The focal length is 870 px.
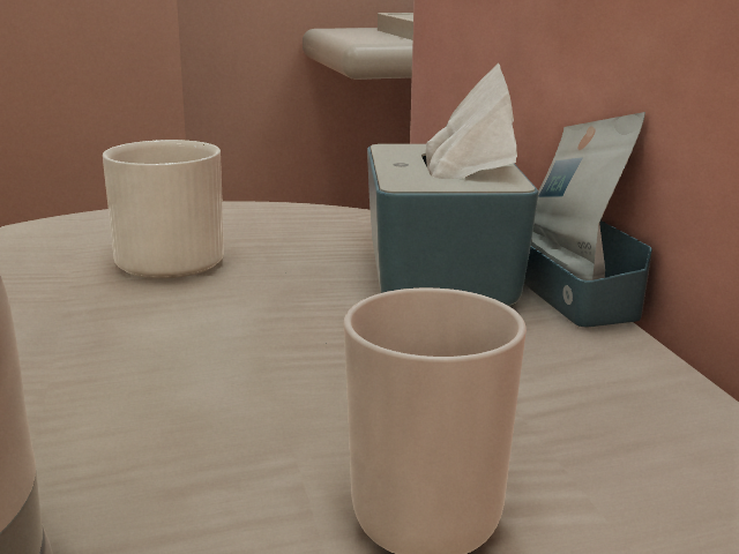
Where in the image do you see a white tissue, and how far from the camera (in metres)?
[448, 152], 0.643 metres

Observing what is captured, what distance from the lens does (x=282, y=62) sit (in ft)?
8.357

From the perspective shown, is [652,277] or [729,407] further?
[652,277]

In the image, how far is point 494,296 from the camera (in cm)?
62.9

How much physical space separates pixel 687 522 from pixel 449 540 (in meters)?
0.119

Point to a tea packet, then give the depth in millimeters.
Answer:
[606, 146], 630 millimeters

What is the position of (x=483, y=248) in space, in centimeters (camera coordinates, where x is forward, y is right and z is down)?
(61.5, 8.0, -2.0)

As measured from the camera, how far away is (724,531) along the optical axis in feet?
1.294

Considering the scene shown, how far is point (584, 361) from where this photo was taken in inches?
21.96

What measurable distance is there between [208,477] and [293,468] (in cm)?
4.2

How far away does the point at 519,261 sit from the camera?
621 mm

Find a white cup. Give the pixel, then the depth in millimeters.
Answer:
[152,232], 671 millimeters

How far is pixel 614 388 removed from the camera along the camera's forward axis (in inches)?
20.63

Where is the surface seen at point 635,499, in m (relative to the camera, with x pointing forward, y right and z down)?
(0.417, 0.127, 0.106)

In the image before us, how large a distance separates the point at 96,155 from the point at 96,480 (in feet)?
7.226

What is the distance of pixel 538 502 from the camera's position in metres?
0.414

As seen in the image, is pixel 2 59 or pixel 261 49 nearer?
pixel 2 59

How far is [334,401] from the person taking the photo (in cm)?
50.6

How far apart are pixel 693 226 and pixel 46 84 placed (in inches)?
85.84

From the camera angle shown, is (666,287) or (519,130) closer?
(666,287)

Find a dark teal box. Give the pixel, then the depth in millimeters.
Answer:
(619, 257), 642 millimeters
